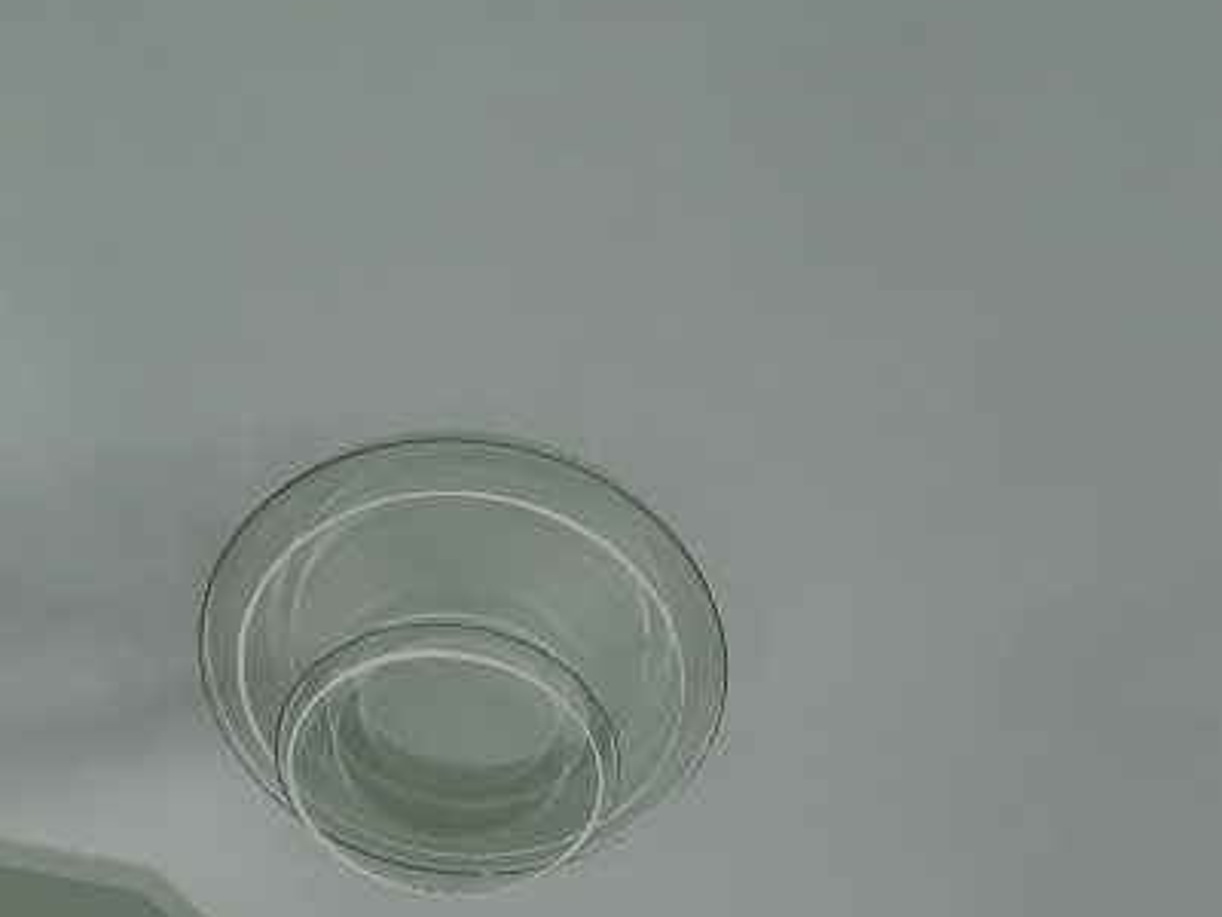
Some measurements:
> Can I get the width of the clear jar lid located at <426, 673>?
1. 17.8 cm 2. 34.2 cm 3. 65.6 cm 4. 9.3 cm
4
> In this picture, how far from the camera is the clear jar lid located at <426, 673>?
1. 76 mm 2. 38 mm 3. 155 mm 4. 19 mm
3
